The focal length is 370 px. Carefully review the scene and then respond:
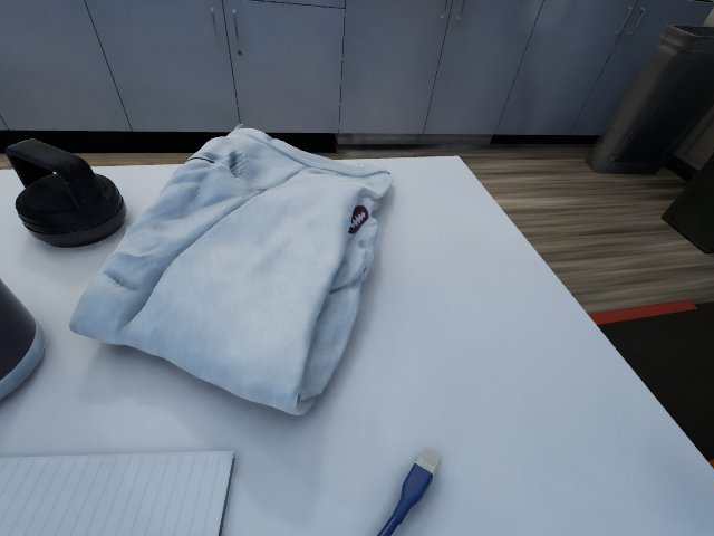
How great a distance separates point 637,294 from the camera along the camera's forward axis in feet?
4.53

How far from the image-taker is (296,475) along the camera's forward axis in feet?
0.73

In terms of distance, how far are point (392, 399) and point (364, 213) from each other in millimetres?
162

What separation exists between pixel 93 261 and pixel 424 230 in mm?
313

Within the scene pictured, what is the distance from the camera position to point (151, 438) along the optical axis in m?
0.23

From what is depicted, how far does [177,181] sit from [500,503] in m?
0.31

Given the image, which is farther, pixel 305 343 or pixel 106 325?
pixel 106 325

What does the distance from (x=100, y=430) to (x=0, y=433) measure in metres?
0.06

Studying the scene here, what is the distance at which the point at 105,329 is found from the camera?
24.2cm

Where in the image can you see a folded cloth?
[198, 269]

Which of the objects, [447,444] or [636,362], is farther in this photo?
[636,362]

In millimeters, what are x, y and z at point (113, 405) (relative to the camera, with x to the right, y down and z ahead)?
(-156, 89, 244)

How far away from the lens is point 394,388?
0.874 ft

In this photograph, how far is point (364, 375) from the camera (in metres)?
0.27

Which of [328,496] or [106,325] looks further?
[106,325]

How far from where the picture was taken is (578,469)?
0.771 ft

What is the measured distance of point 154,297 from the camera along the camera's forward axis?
0.801ft

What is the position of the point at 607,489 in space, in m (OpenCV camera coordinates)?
(0.162, 0.143, 0.227)
